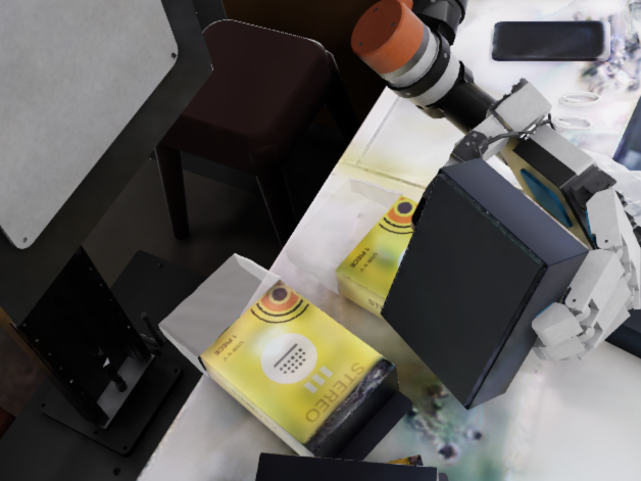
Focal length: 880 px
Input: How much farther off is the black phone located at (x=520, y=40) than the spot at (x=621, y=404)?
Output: 12.5 inches.
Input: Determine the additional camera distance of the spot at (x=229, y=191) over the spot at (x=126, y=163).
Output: 54.4 inches.
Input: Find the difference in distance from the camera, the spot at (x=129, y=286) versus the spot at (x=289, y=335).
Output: 22.5 inches.
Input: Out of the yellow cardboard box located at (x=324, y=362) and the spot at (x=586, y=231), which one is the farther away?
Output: The yellow cardboard box located at (x=324, y=362).
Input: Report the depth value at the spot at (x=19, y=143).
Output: 24.6 inches.
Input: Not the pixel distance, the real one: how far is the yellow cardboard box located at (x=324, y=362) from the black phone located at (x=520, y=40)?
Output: 22.8 inches.
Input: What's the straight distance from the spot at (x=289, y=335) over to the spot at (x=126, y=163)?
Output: 12.3 inches.
